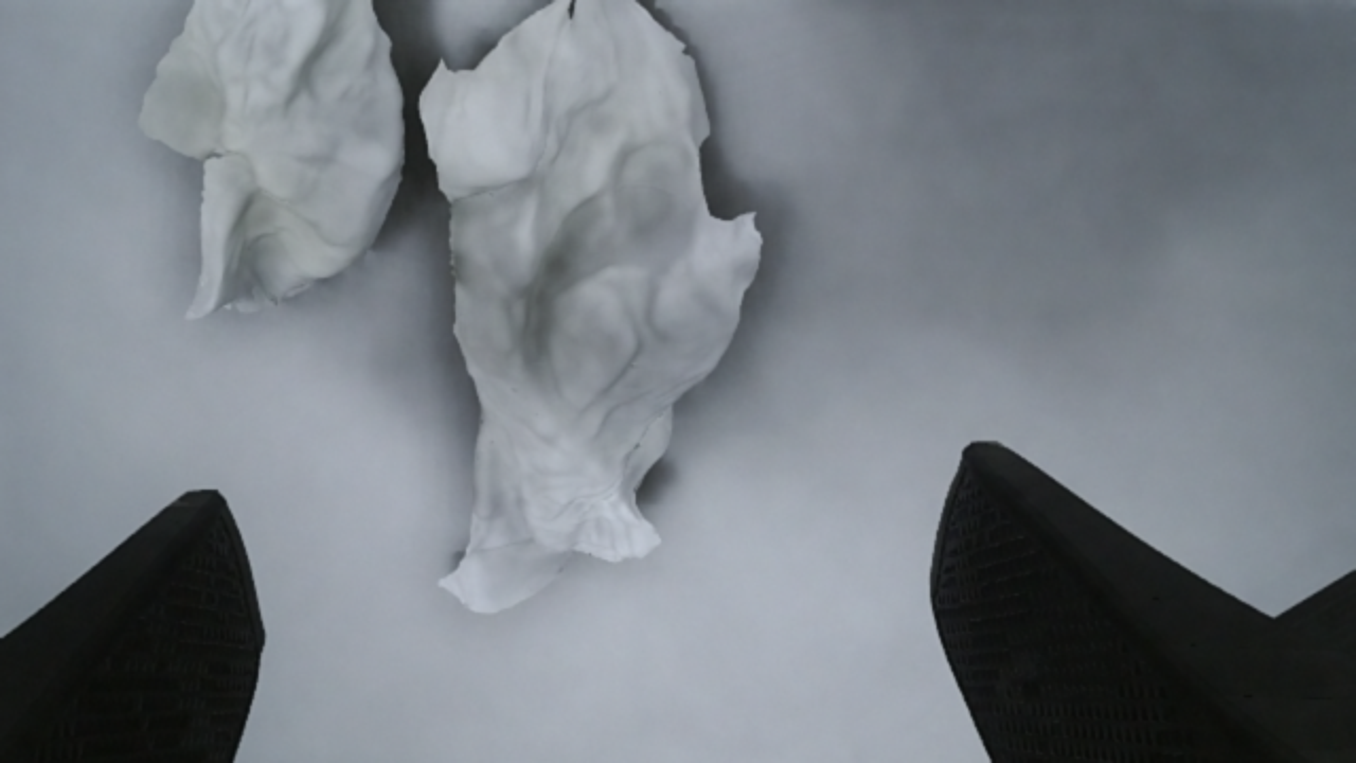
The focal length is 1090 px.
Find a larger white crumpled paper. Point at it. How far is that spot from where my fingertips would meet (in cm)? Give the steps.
Where the fingertips would meet: pixel (603, 533), depth ≈ 12.3 cm
Larger white crumpled paper: pixel (568, 278), depth ≈ 14.9 cm
Ahead = object depth - fingertip depth = 14.9 - 12.3 = 2.6 cm
Right of the fingertips ≈ -0.7 cm
Down from the fingertips ≈ -3.1 cm
Total distance = √(ahead² + right² + down²) = √(2.6² + (-0.7)² + (-3.1)²) = 4.1 cm
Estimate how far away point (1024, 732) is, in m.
0.104
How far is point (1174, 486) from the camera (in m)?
0.193
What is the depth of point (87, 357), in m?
0.162
